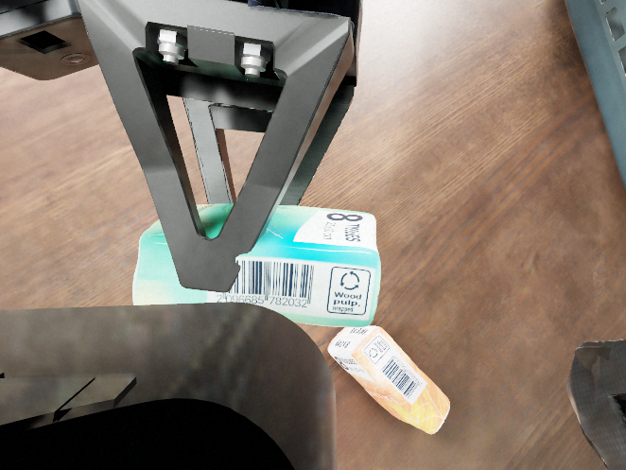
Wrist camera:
> Depth reading at the spot at (74, 269)?
About 0.291 meters
> What's the depth to the orange tissue packet located at (385, 384)?
About 0.288 meters
> From this vantage point, how far off is the spot at (297, 48)?
About 0.115 meters
> What distance is the spot at (380, 302) from the camera at?
About 0.352 meters
> I'm trying to figure out if the spot at (450, 419) or the spot at (31, 153) is closer to the camera. Which?
The spot at (31, 153)
> Would you say the spot at (182, 122) or the spot at (566, 100) is farther from the camera?
The spot at (566, 100)
> Measure the orange tissue packet located at (385, 384) to the spot at (297, 48), straight line.
About 0.222 meters
